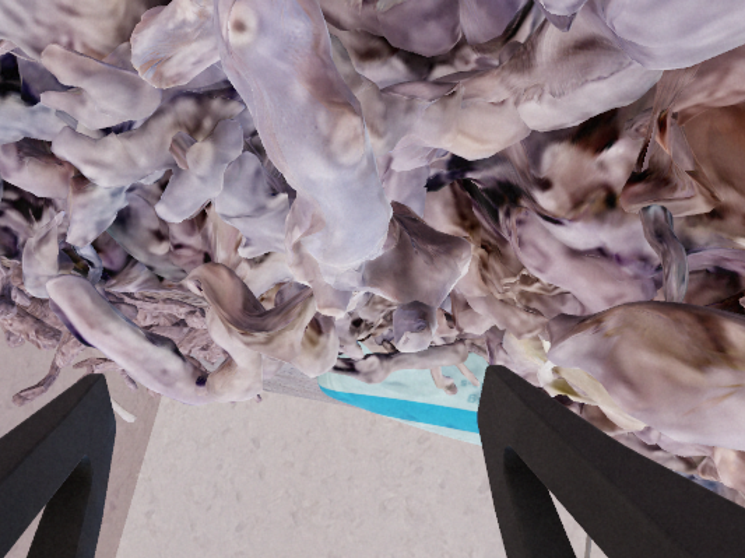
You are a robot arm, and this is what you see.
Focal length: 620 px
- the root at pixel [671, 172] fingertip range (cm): 23
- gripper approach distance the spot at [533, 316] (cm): 25
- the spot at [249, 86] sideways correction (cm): left 1
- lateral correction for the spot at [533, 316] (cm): right 17
